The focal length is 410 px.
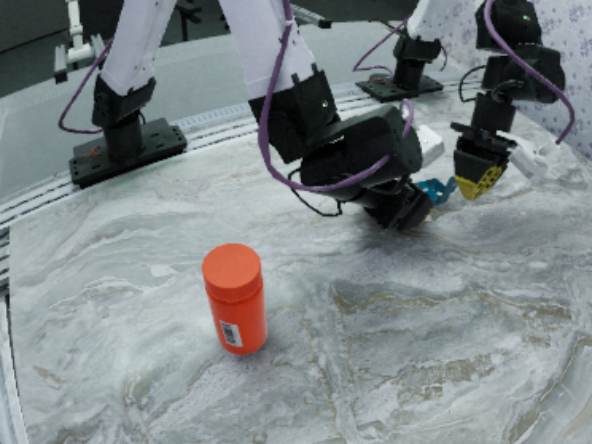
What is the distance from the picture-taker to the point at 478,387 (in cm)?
36.2

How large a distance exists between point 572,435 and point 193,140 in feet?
2.291

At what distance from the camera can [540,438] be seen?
0.312 meters

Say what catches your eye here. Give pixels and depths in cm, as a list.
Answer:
- orange pill bottle [233,328]: 35.6 cm
- orange bottle cap [244,277]: 32.7 cm

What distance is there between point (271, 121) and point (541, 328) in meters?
0.394

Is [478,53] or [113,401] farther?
[478,53]

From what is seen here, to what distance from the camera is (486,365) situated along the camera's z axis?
1.250 feet

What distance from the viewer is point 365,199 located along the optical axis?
0.462 meters

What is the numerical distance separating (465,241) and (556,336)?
18.2cm

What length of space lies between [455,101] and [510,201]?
0.372m

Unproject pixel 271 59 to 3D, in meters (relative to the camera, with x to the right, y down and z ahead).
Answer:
(-0.028, -0.153, 0.365)

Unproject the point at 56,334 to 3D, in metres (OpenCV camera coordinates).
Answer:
(-0.279, 0.118, 0.399)

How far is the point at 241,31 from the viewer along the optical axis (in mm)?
365

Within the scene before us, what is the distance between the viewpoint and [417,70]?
0.812 metres

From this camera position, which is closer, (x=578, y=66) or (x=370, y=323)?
(x=370, y=323)

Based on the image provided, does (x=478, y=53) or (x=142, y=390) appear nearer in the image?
(x=142, y=390)

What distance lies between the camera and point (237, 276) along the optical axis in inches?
12.90

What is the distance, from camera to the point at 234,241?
1.673 ft
